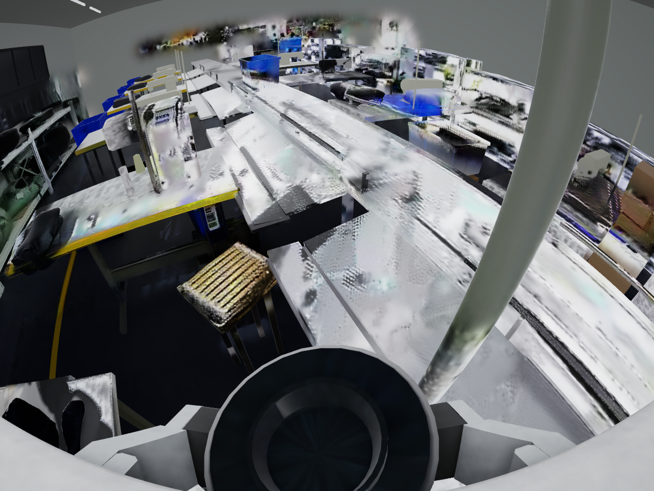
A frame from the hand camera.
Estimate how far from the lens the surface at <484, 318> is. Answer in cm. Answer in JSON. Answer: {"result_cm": 12.5}
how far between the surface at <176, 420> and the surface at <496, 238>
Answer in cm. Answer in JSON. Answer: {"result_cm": 12.0}
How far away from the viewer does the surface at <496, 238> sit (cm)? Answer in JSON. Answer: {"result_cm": 10.3}
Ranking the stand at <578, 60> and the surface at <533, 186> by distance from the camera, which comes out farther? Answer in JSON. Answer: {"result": "surface at <533, 186>"}
